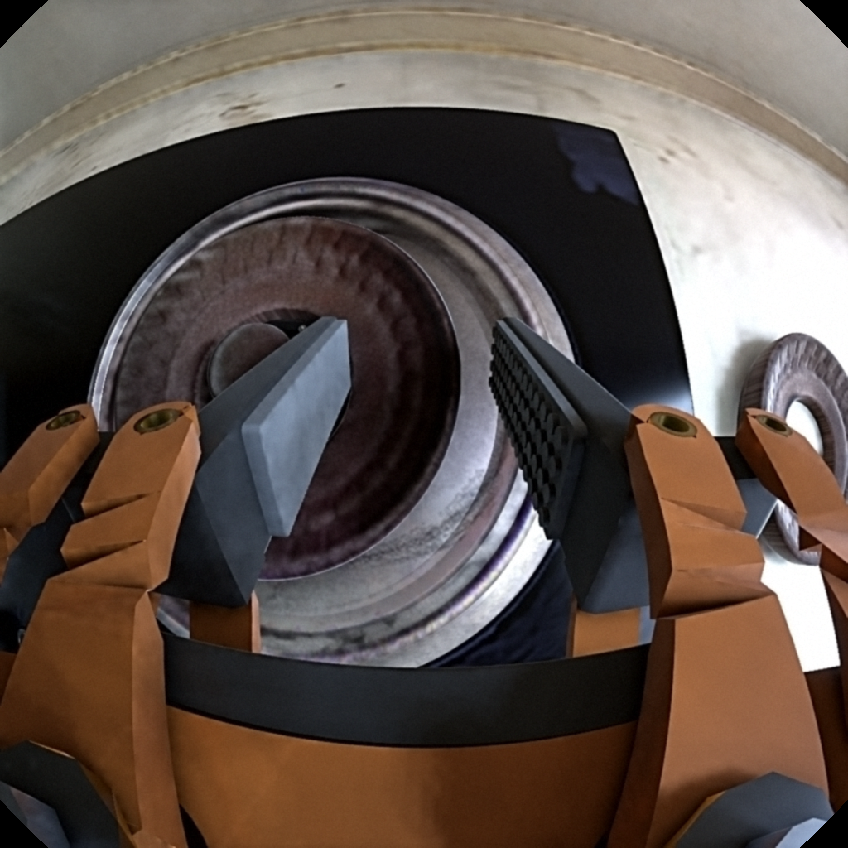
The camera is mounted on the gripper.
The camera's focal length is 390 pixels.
Operator: Please report the left/right offset of the spot at (x=706, y=305) from the gripper. Answer in inches.
Robot: Right by 5.6 inches.
Operator: What lateral offset do the fingertips have to make up to be aligned with the spot at (x=826, y=441)? Answer in inches.
Robot: Right by 9.1 inches.
Operator: What is the depth value of the spot at (x=826, y=441)? Answer in inches.
Robot: About 5.4 inches.
Operator: Across and up/down, how far is the spot at (x=265, y=128) from where the TCP is pointing? Answer in inches.
Robot: Left by 3.5 inches / up by 4.1 inches.
